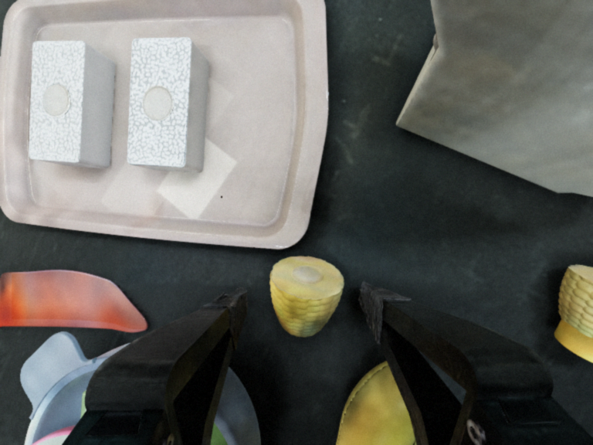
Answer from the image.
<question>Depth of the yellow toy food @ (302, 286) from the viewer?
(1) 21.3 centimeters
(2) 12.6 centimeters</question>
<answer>2</answer>
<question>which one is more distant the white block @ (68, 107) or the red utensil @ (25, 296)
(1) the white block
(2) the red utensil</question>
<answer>2</answer>
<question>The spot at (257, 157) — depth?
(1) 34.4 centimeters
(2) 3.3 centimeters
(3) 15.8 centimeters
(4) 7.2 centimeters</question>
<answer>3</answer>
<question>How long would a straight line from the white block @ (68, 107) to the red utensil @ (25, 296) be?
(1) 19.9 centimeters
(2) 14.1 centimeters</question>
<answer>2</answer>
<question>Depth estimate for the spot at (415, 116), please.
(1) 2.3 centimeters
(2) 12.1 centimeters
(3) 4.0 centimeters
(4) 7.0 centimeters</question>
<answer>2</answer>
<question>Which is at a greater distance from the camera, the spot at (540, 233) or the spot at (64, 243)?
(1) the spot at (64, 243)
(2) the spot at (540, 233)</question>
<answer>1</answer>
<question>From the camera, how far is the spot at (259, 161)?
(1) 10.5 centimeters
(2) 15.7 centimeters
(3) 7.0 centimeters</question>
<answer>2</answer>
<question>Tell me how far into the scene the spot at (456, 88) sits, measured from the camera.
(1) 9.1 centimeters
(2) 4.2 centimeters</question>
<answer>1</answer>
